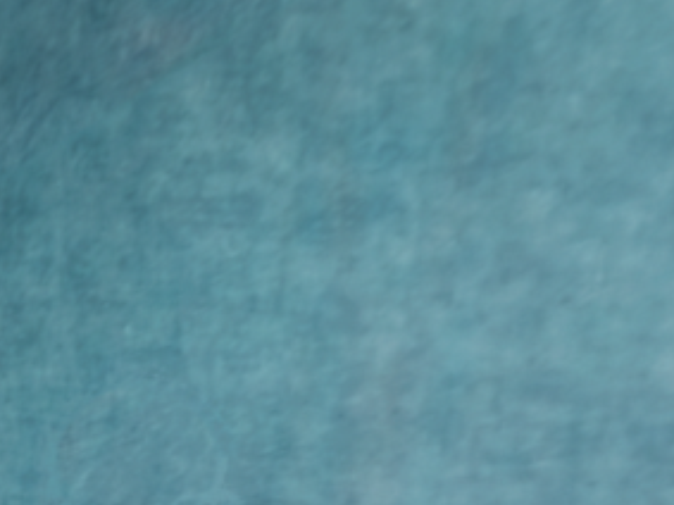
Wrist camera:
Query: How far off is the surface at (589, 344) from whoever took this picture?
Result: approximately 14.8 inches
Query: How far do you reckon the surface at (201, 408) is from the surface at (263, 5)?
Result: approximately 5.8 inches
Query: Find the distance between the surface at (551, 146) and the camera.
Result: approximately 14.1 inches
